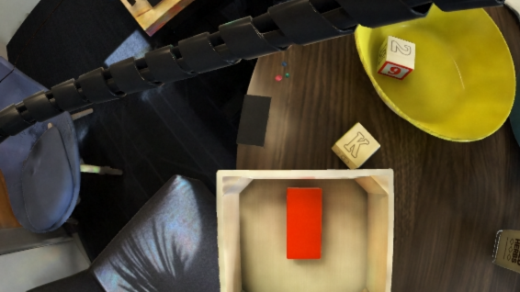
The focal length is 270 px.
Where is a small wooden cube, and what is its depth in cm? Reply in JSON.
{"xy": [361, 143], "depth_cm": 22.4}
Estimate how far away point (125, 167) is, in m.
1.305
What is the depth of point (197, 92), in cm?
134.6
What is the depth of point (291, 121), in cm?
25.6
